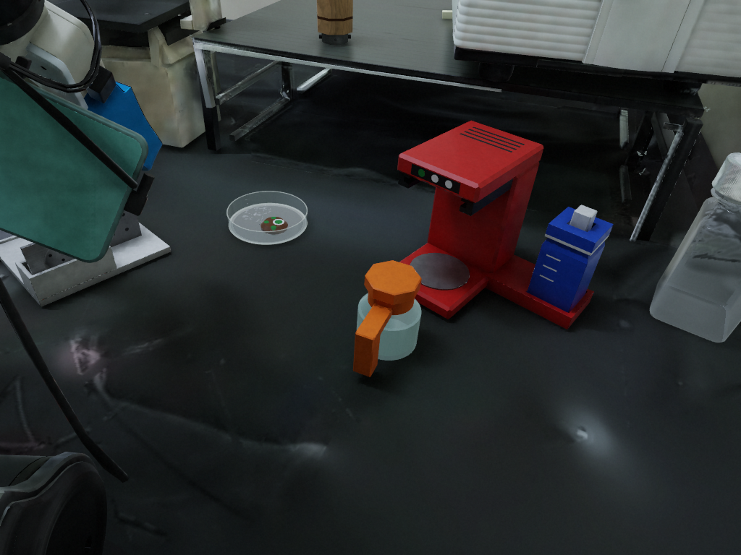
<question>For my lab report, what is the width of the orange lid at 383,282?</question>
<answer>Approximately 46 millimetres</answer>
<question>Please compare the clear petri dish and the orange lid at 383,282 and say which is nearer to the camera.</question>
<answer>The orange lid</answer>
